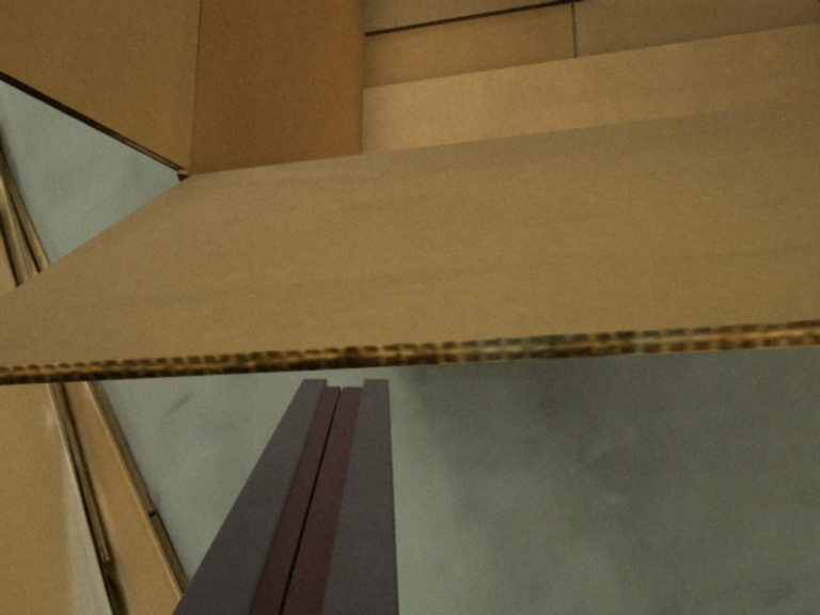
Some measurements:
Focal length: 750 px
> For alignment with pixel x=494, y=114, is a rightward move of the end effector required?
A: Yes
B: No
A: Yes
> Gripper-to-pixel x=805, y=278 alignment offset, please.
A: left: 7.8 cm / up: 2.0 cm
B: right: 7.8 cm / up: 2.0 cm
B: right: 7.8 cm / up: 2.0 cm
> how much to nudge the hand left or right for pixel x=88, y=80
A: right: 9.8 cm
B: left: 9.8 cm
B: left: 9.8 cm
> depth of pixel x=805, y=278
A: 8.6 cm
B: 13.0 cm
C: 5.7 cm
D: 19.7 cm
B: 13.0 cm
